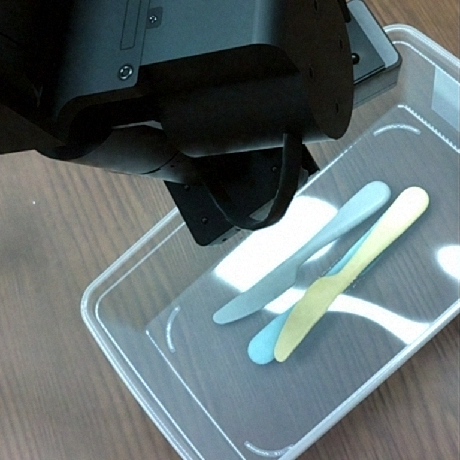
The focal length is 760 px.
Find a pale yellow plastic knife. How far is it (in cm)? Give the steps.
Pixel: (403, 211)
Endpoints: (274, 347), (422, 189)
Span in pixels = sqrt((422 - 274)**2 + (347 - 189)**2) = 216 px
True span ~ 16.7 cm
Depth = focal length * true span / span in pixels = 760 * 16.7 / 216 = 58.8 cm
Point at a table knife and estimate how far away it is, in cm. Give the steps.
Pixel: (289, 270)
Endpoints: (226, 323), (388, 186)
Span in pixels = sqrt((388 - 226)**2 + (323 - 186)**2) = 212 px
True span ~ 16.6 cm
Depth = focal length * true span / span in pixels = 760 * 16.6 / 212 = 59.5 cm
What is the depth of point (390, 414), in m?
0.56
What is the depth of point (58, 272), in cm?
65.9
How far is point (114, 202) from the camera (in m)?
0.67
